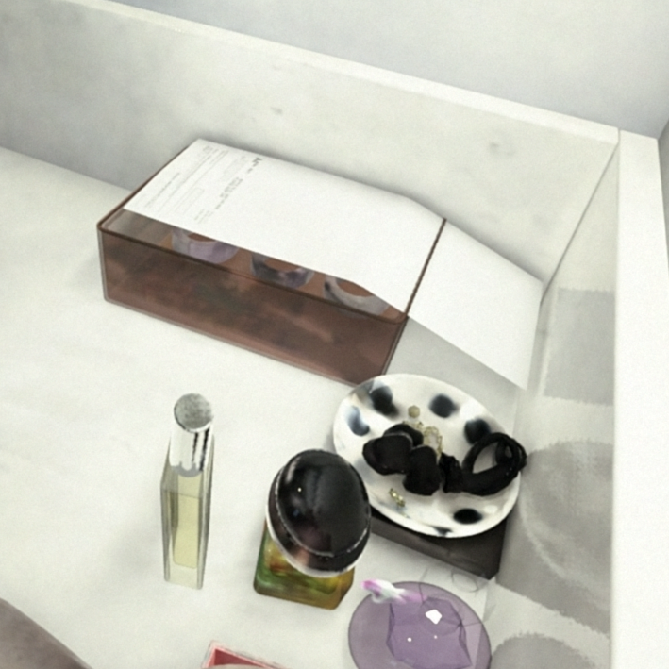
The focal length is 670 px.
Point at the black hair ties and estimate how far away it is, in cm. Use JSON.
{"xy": [397, 444], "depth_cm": 34.0}
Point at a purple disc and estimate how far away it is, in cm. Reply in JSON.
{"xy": [391, 648], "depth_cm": 28.2}
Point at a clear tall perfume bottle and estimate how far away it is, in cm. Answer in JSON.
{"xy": [185, 517], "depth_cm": 28.8}
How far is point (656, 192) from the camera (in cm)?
35.8
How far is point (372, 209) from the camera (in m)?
0.462
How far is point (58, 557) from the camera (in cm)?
33.6
